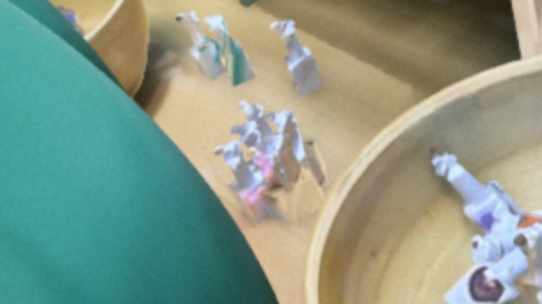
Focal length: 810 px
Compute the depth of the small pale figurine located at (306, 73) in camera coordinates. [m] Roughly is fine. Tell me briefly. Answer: Roughly 0.74 m.
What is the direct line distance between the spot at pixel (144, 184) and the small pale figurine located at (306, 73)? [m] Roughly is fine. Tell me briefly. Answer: About 0.48 m apart.
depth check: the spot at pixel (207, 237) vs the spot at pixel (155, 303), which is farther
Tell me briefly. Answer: That would be the spot at pixel (207, 237).
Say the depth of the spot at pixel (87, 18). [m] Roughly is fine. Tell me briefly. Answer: Roughly 0.92 m.
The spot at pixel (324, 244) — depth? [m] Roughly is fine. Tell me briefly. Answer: That's 0.46 m.
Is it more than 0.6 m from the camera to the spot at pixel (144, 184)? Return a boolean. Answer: false
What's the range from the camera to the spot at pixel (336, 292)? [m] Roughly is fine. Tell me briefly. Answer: Roughly 0.45 m.
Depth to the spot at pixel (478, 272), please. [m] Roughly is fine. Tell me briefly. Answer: The depth is 0.47 m.
